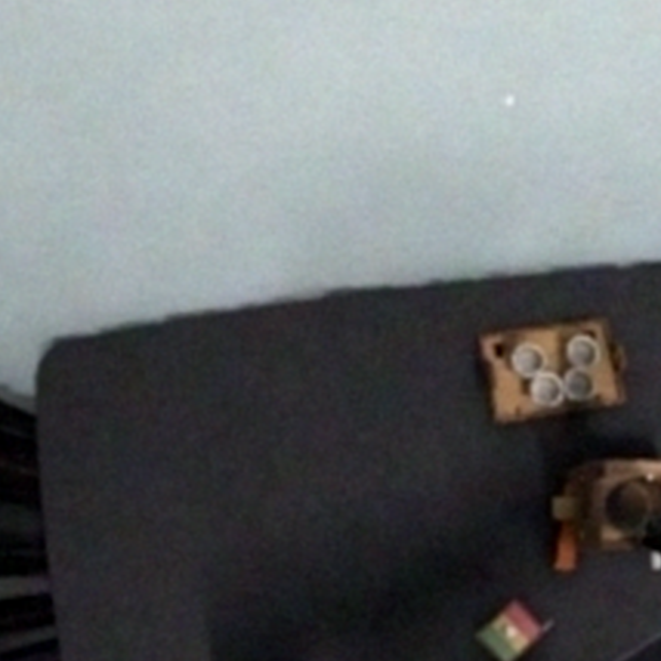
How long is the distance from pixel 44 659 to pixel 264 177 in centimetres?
103.2

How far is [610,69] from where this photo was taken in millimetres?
501

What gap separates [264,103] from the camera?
0.516 meters

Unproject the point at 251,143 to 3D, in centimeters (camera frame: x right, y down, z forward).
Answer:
(-6.6, -15.6, 56.6)

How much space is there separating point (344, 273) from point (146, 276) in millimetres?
239

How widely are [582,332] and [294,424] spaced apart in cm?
37.9

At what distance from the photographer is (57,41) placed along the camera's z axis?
0.409 meters

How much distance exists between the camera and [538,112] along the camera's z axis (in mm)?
560

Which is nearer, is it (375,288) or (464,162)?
(464,162)

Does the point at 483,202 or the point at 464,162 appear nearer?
the point at 464,162

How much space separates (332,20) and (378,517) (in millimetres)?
557

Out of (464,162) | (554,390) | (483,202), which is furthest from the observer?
(554,390)

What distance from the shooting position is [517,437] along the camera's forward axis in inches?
32.05

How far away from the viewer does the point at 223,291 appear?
0.863m

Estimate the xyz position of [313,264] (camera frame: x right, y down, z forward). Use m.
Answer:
(-0.020, -0.078, 0.821)

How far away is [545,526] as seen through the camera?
779mm

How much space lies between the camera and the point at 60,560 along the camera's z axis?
0.791 metres
